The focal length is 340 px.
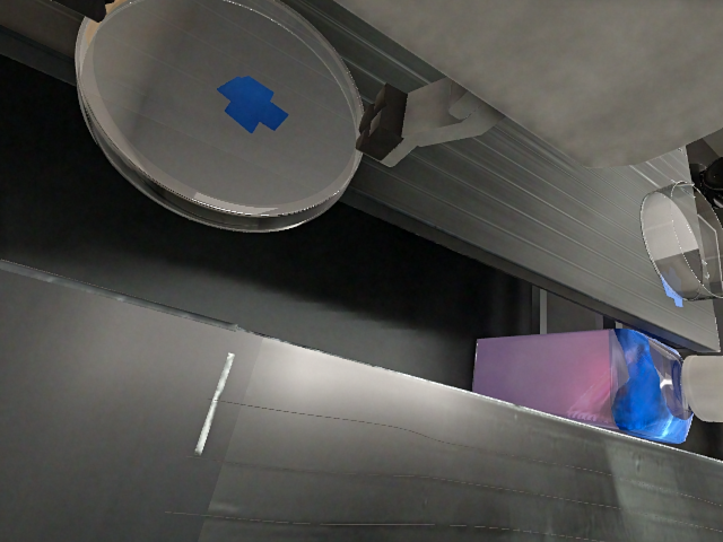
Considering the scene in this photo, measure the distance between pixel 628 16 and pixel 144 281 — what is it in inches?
10.52

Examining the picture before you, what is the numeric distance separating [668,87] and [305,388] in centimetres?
12.2

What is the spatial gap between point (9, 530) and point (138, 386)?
3.7cm

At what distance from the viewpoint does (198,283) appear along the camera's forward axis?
0.25 meters

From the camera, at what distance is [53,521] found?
3.25 inches

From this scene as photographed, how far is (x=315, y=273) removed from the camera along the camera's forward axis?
29.4 cm

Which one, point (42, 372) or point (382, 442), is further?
point (382, 442)

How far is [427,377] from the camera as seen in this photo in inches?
12.68

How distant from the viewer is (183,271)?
24.8 cm

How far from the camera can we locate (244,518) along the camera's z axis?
10.0 centimetres

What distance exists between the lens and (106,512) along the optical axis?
87 millimetres

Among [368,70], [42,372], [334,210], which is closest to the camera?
[42,372]

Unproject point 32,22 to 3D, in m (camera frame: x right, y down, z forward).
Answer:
(-0.098, -0.074, 0.103)

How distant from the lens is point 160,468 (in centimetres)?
9.4

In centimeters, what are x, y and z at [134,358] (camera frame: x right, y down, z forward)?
(-6.4, 2.5, 9.7)

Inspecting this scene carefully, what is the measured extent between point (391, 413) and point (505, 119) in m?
0.18

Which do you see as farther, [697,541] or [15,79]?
[15,79]

